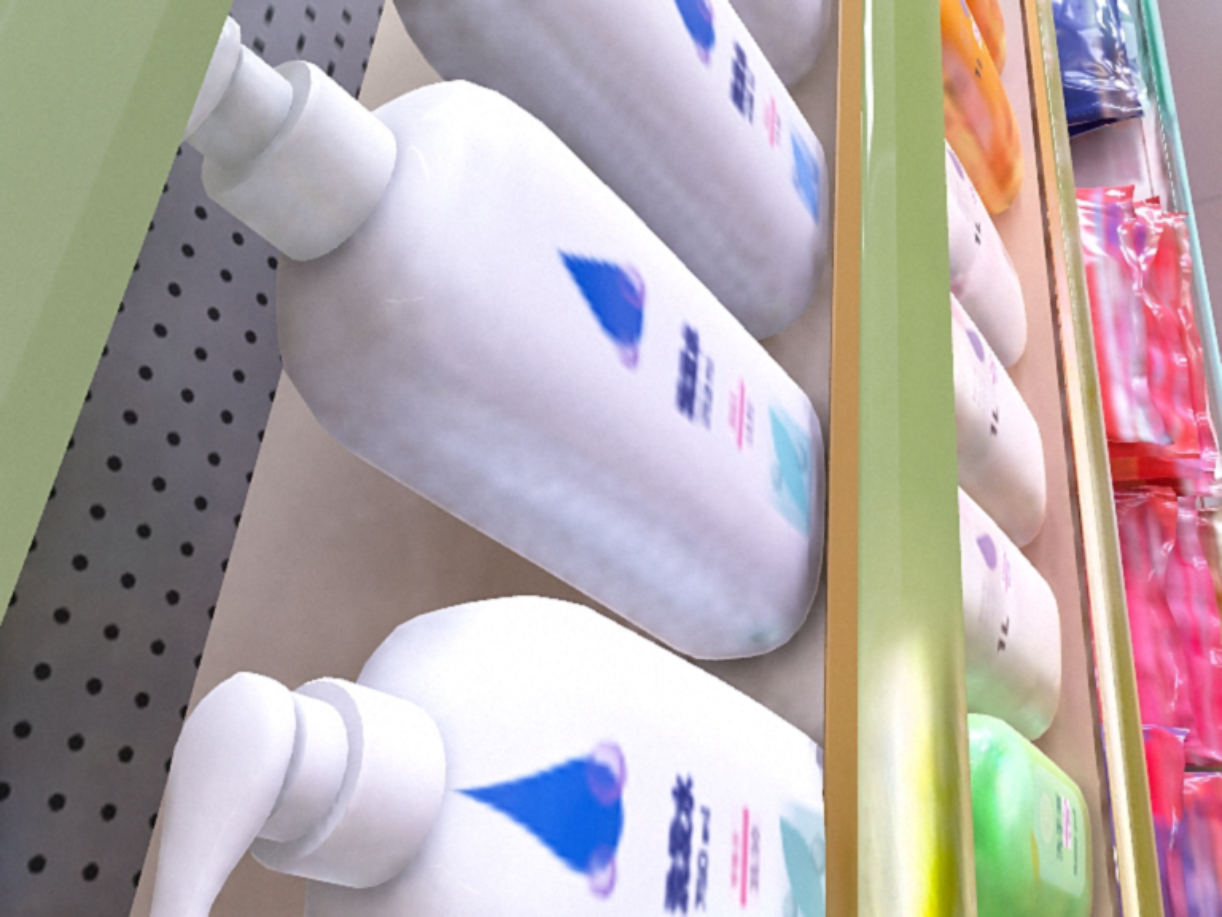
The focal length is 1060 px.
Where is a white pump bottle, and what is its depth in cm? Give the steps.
Pixel: (632, 491)
Edge pixels: (479, 531), (666, 247)
Apparent span = sqrt((666 - 479)**2 + (531 - 247)**2) = 340 px
True span ~ 9.0 cm
Distance = focal length * true span / apparent span = 1060 * 9.0 / 340 = 28.1 cm
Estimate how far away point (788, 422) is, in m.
0.327
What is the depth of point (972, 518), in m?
0.492
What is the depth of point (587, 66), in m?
0.289
